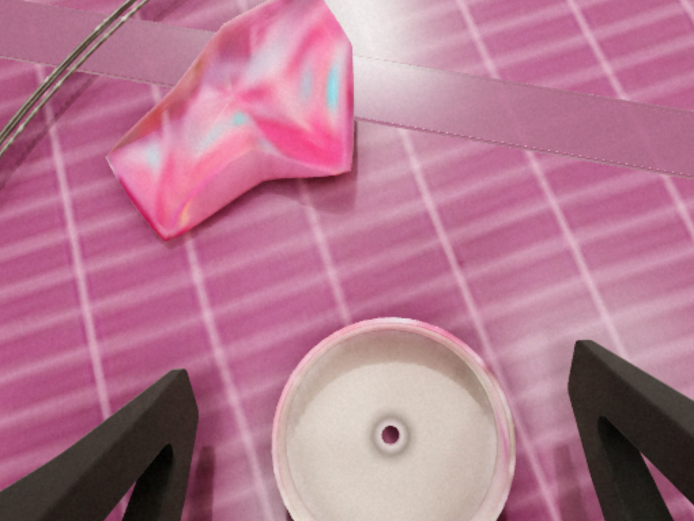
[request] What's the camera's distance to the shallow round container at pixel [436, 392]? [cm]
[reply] Roughly 13.0 cm from the viewpoint.
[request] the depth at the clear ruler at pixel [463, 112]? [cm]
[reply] That's 14.5 cm.
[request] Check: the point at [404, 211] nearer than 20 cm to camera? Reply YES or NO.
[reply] YES.
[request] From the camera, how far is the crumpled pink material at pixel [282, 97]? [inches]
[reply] About 5.4 in from the camera.
